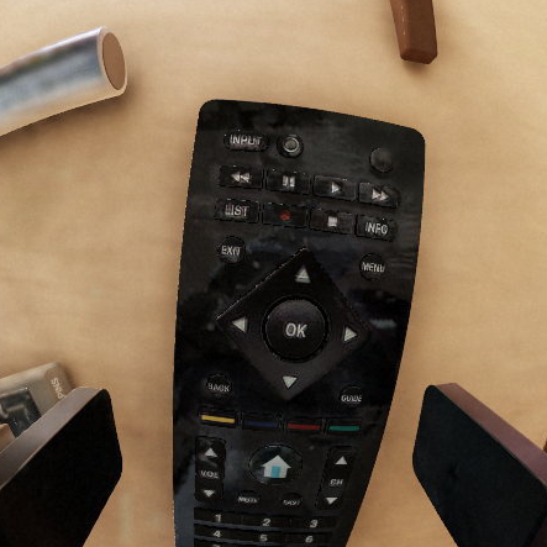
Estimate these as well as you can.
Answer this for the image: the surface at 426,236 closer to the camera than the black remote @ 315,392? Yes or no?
no
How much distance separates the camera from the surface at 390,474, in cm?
10.7
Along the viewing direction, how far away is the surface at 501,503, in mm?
31
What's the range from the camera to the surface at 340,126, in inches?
2.8
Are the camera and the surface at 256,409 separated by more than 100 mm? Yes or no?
no
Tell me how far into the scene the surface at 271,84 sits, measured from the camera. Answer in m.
0.095
